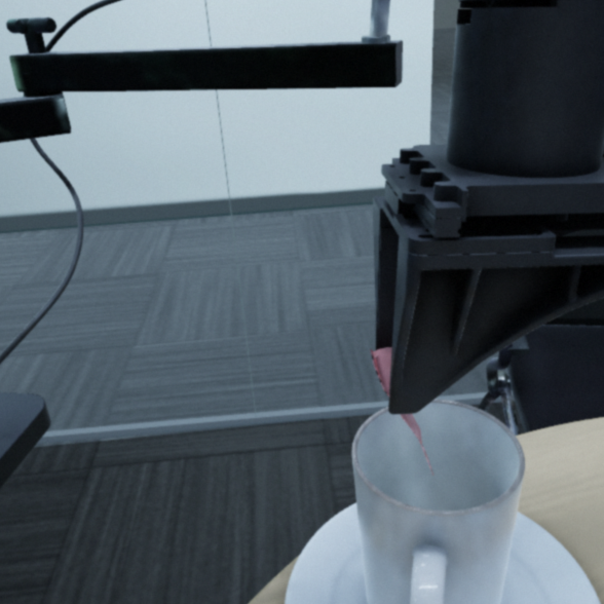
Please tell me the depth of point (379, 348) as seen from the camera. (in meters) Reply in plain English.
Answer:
Somewhere near 0.284 meters.
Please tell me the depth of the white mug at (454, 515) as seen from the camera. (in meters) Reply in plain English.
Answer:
Somewhere near 0.284 meters.
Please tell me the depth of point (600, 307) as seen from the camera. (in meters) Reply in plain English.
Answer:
Somewhere near 1.190 meters.
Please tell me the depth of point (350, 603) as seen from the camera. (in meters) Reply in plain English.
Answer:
Somewhere near 0.385 meters.
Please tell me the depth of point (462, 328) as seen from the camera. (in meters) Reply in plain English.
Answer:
Somewhere near 0.230 meters.
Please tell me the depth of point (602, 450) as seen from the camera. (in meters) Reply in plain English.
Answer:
Somewhere near 0.491 meters.
